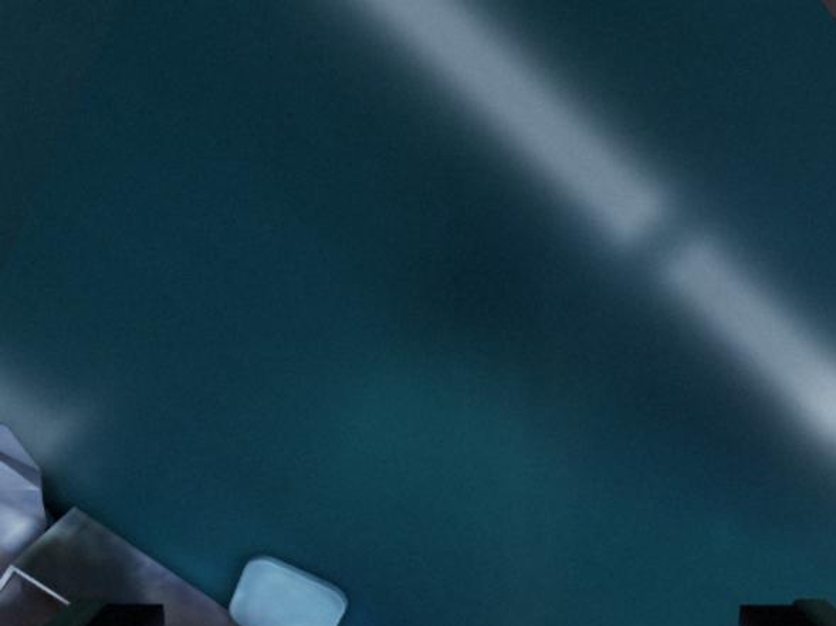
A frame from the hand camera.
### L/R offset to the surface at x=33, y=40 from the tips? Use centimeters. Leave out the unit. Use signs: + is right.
-17.0

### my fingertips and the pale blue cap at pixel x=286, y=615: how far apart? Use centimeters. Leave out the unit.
30.4

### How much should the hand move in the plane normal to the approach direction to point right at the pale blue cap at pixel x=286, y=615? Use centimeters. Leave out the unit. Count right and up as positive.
(-10.2, -16.4)

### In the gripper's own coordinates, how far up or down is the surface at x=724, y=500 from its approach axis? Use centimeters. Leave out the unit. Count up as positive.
-6.2

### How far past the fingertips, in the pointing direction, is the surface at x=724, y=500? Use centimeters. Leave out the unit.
17.5

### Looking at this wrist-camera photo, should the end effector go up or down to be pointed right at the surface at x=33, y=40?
up

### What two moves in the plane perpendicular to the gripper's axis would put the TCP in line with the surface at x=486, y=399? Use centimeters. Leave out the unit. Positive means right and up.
(1.5, -1.4)

